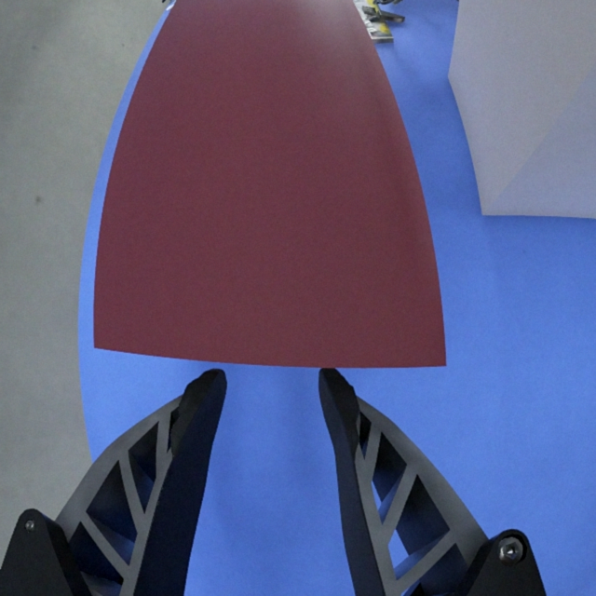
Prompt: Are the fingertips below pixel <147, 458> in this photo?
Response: no

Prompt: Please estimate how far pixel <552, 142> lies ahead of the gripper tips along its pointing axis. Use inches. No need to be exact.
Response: 1in

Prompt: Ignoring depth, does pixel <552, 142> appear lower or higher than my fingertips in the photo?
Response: higher

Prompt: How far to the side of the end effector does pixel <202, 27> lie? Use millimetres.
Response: left 31mm

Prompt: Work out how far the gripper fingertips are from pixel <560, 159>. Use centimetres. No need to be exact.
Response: 15cm

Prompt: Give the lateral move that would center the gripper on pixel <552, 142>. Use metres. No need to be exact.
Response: right 0.10m

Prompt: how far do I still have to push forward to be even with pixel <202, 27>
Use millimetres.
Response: 61mm

